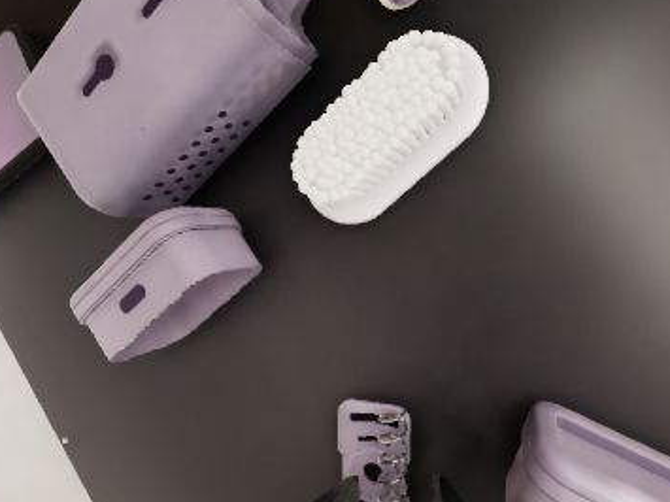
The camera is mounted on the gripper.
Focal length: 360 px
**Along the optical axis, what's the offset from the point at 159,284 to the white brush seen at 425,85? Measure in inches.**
-1.8

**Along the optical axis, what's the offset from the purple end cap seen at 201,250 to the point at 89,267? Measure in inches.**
3.5

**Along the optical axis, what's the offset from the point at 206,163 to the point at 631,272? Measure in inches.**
-2.8

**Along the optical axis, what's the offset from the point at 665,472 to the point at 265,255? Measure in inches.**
3.5

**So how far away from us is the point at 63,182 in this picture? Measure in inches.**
10.1

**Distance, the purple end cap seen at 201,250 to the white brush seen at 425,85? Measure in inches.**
4.2

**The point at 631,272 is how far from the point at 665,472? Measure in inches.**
2.8

